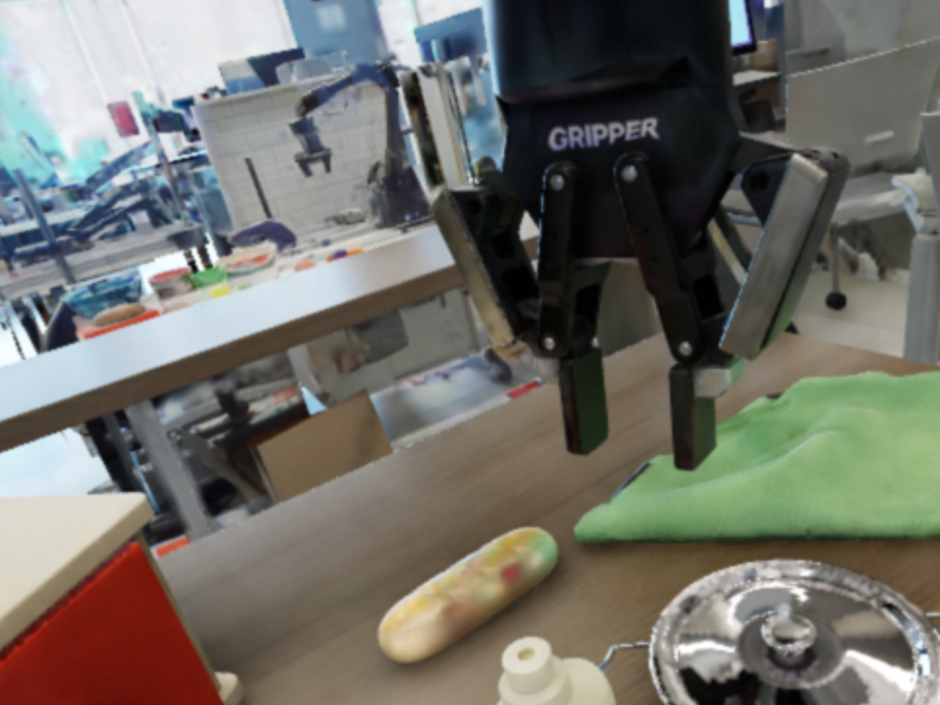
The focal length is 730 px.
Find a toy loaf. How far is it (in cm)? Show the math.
Location: (405, 639)
Edge pixels: (383, 649), (552, 537)
Size in pixels = sqrt((552 - 383)^2 + (649 - 537)^2) = 203 px
Physical size ≈ 9.7 cm
Depth = focal length * physical size / size in pixels = 730 * 9.7 / 203 = 34.9 cm
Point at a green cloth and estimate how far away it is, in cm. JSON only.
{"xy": [876, 471], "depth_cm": 37.7}
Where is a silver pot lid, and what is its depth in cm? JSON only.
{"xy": [823, 692], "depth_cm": 24.0}
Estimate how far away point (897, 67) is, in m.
1.71
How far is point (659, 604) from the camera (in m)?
0.34
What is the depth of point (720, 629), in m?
0.28
